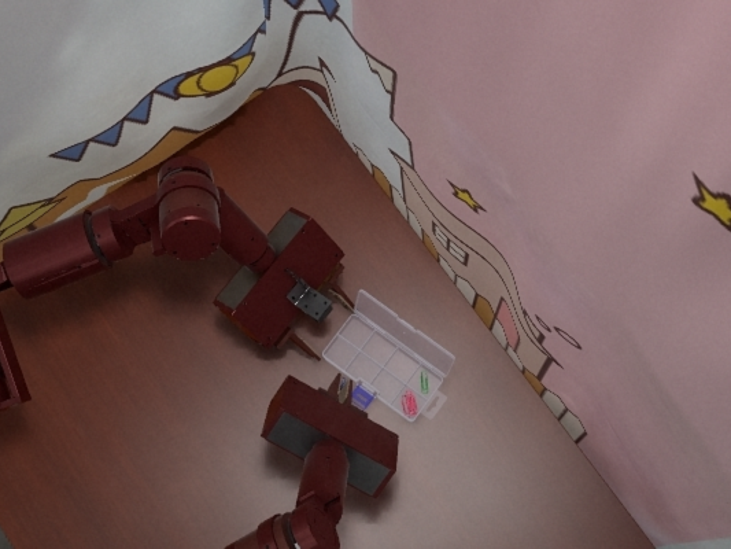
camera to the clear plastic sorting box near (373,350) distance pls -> Around 158 cm.
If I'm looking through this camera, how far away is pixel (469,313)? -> Around 160 cm.
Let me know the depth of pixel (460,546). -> Around 153 cm.
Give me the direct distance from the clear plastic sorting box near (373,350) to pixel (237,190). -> Around 26 cm.
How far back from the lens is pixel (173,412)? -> Around 157 cm.
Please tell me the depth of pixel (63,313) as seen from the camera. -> Around 160 cm.
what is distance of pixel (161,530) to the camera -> Around 154 cm.
